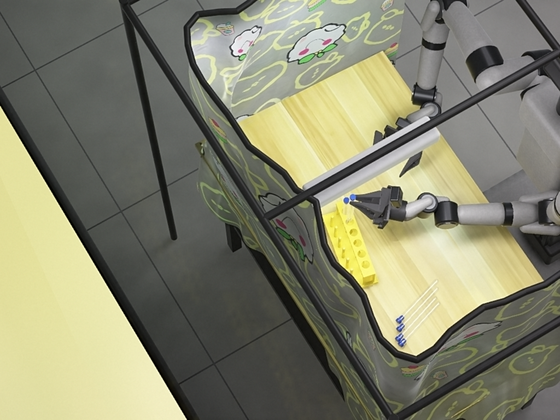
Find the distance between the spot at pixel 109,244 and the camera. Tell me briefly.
The spot at pixel 109,244 sits about 512 cm away.
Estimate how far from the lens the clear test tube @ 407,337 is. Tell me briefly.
420 cm from the camera.
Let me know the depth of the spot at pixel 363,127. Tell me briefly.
It's about 444 cm away.
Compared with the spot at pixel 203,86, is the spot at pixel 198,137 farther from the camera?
yes
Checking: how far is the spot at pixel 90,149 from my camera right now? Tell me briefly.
Close to 524 cm.
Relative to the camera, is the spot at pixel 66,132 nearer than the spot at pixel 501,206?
no
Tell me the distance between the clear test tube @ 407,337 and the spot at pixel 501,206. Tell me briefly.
Looks like 43 cm.
